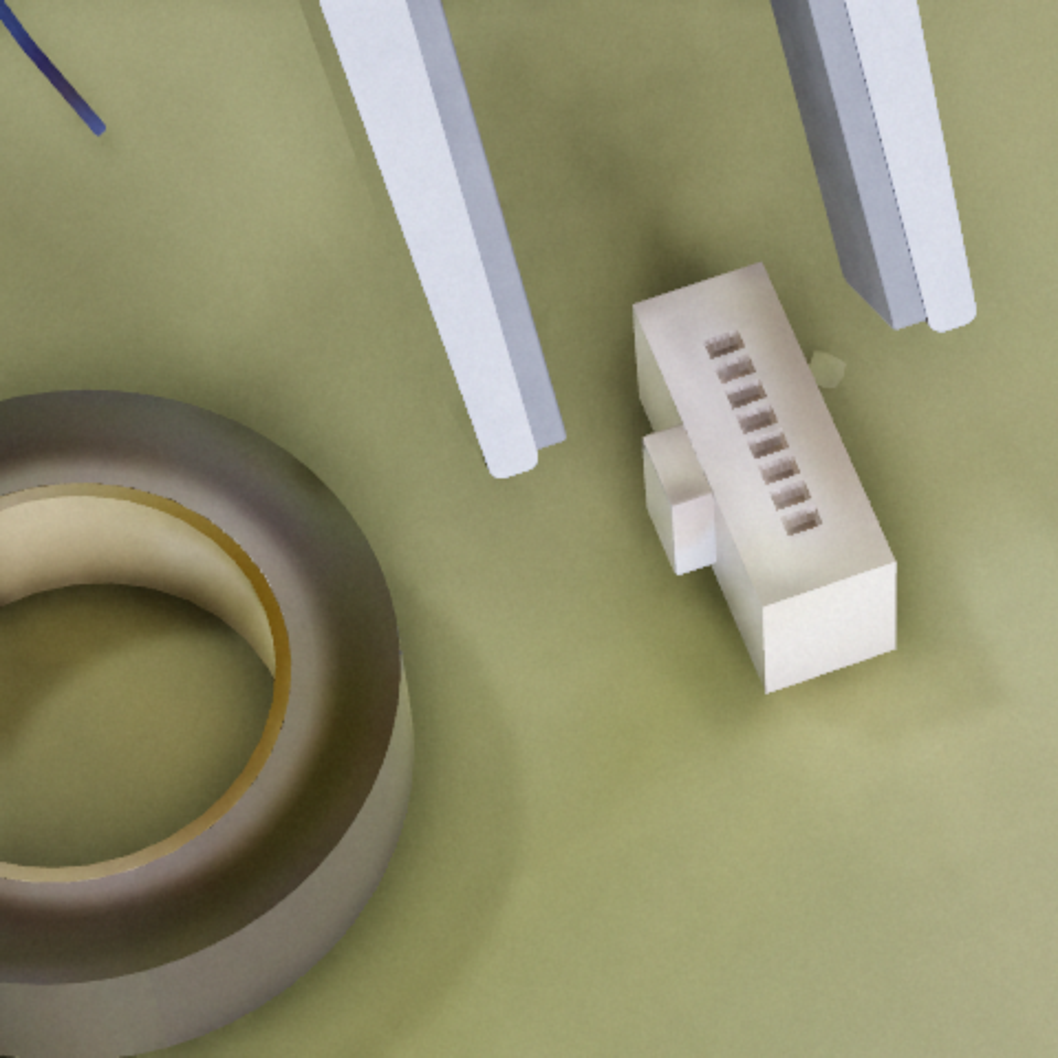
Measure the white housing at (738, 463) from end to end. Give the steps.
Actual size ≈ 3.7 cm
Opposite edges: (663, 294), (830, 670)
Size in the image = √((830 - 663)² + (670 - 294)²) = 411 px
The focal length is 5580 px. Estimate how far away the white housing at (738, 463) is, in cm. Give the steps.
Depth = focal length × actual size / size in the image = 5580 × 3.7 / 411 = 50.2 cm
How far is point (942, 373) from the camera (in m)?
0.524
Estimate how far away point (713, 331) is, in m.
0.506
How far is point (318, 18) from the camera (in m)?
0.472
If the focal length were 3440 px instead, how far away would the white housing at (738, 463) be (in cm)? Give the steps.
Depth = focal length × actual size / size in the image = 3440 × 3.7 / 411 = 31.0 cm
